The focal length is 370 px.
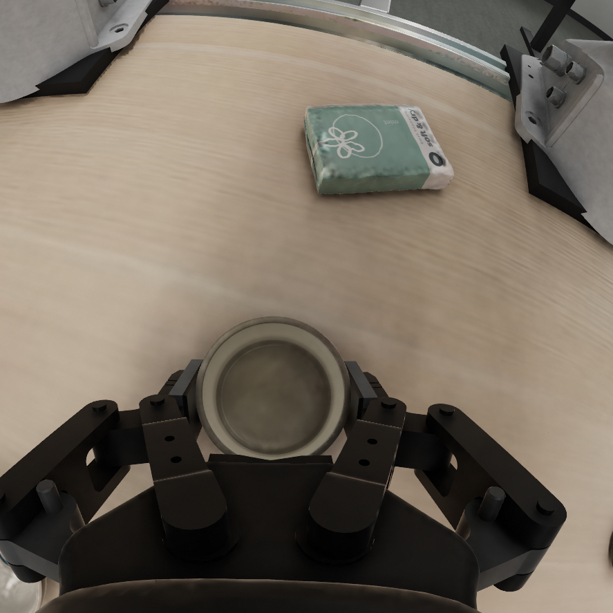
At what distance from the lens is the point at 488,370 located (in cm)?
18.1

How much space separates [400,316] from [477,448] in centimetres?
10.2

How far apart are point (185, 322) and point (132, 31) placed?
260mm

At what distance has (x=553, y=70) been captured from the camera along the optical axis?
0.215 metres

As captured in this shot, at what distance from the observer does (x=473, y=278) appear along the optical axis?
197 millimetres

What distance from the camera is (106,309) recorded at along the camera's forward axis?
0.167 metres

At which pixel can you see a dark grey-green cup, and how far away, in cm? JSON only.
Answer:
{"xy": [242, 382], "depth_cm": 15.7}

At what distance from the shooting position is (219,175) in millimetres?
198

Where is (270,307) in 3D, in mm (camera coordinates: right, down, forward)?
(-17, 1, 177)

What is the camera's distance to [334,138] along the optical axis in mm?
189

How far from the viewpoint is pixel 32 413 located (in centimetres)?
14.6

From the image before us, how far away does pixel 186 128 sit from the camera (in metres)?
0.207

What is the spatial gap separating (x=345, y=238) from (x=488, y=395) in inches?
4.47

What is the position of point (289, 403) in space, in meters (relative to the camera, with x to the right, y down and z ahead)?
(-0.007, 0.042, 0.156)

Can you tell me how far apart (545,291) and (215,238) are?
202mm

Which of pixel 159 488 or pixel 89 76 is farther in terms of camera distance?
pixel 89 76

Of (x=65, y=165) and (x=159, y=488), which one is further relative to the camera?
(x=65, y=165)

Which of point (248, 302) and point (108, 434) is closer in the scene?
point (108, 434)
